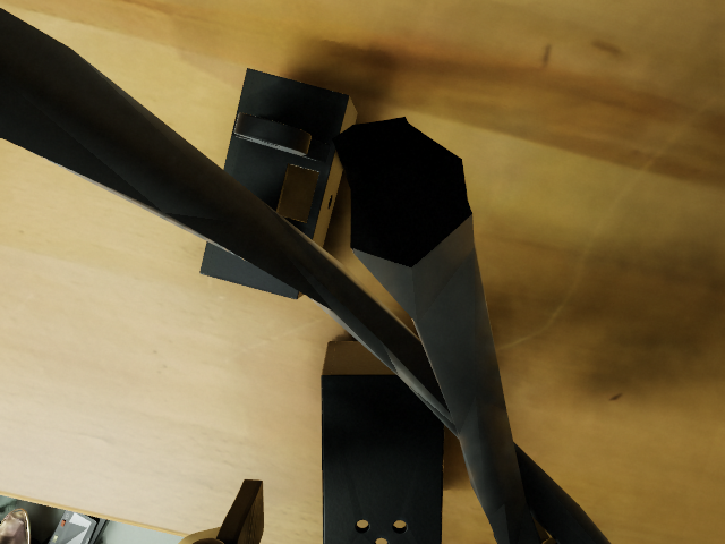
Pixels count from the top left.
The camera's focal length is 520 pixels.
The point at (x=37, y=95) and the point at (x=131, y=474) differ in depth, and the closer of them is the point at (x=37, y=95).
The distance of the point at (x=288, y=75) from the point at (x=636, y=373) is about 196 millimetres.
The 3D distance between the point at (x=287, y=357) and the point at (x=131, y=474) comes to 90 millimetres.
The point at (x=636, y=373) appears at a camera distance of 229 millimetres.
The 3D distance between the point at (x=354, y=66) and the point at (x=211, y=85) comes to 59 millimetres.
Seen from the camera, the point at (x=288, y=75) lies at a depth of 211 millimetres.
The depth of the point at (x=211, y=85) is 211 millimetres.
